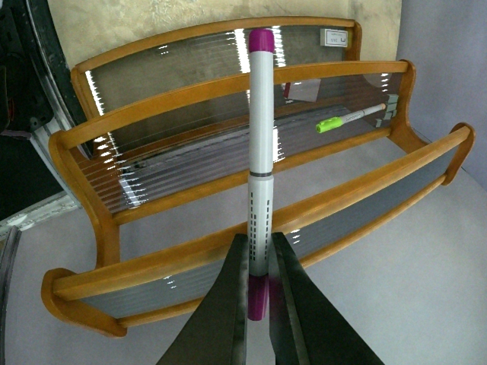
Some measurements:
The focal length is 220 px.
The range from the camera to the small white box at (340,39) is 13.3 in.
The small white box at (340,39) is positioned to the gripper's right.
